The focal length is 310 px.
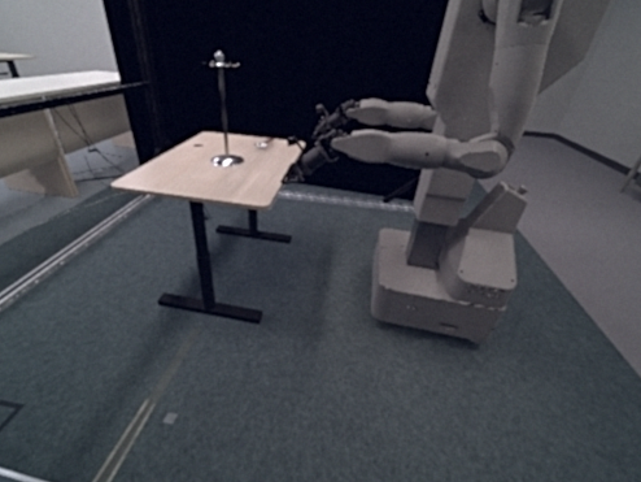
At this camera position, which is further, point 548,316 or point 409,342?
point 548,316

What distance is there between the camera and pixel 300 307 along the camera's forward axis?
1.509 meters

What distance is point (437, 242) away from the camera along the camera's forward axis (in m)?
1.370

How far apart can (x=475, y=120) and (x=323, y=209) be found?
1.413 metres

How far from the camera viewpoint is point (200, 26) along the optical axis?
6.735ft

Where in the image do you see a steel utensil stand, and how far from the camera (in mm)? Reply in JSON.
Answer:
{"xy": [236, 160], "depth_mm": 1320}

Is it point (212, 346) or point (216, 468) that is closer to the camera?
point (216, 468)

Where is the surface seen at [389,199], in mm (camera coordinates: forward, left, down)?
(2453, -519, -339)

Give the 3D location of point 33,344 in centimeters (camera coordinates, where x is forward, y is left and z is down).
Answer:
(117.2, 117.2, 41.6)

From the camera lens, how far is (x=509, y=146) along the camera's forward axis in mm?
895

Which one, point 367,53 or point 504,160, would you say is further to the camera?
point 367,53

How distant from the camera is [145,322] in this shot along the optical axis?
4.349ft

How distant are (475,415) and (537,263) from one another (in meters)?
1.265

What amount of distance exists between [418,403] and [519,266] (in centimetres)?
124.0

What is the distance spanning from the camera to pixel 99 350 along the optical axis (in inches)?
46.94

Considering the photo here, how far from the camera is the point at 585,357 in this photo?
1.460 meters

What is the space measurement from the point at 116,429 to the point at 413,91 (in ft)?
7.930

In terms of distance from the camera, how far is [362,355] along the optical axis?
1.329 m
